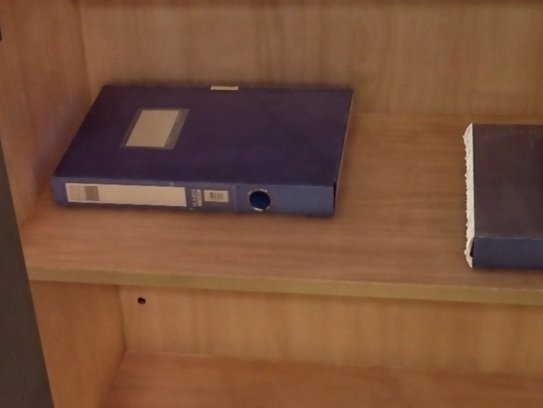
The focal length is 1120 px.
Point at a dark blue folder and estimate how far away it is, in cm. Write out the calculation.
Position in the image: (137, 150)
Edges: (71, 141), (344, 152)
Apparent span = √((344 - 71)² + (152 - 141)²) = 273 px
Real span ≈ 32.0 cm
Distance = focal length · real span / apparent span = 1120 · 32.0 / 273 = 131.3 cm
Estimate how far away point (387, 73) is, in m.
1.363
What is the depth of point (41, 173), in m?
1.293
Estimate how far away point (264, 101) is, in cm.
135.8
